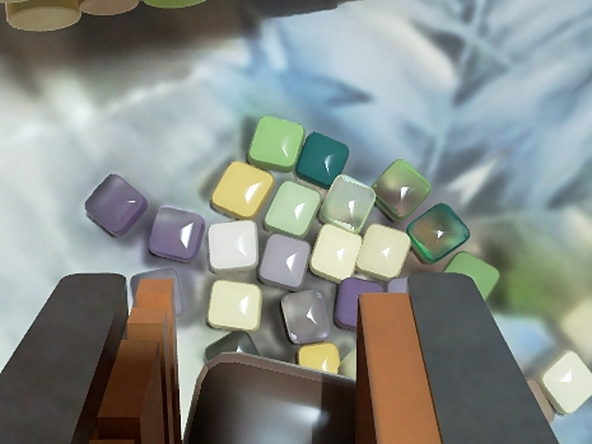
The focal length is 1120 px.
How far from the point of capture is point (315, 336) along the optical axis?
0.248 metres

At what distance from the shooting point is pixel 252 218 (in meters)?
0.254

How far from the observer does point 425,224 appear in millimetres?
251

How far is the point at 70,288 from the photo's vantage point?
0.221 ft

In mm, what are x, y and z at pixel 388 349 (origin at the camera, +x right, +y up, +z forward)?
(5, -7, 61)

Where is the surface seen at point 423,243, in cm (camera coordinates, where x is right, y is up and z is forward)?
(2.8, -0.5, 25.1)

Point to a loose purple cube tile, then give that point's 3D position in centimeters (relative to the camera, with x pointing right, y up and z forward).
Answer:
(178, 235), at (-2.6, -0.3, 25.2)

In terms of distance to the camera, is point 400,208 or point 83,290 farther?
point 400,208

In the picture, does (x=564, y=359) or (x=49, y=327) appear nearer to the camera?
(x=49, y=327)

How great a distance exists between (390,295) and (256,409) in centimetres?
1.2

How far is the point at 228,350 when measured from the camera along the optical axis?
248mm

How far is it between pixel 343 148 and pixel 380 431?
204 millimetres

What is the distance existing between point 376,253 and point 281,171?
0.029 meters

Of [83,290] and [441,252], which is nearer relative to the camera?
[83,290]

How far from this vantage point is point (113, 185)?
0.254 meters

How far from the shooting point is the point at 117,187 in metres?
0.254

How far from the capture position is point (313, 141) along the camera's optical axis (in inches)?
10.04

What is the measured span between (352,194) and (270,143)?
0.071 feet
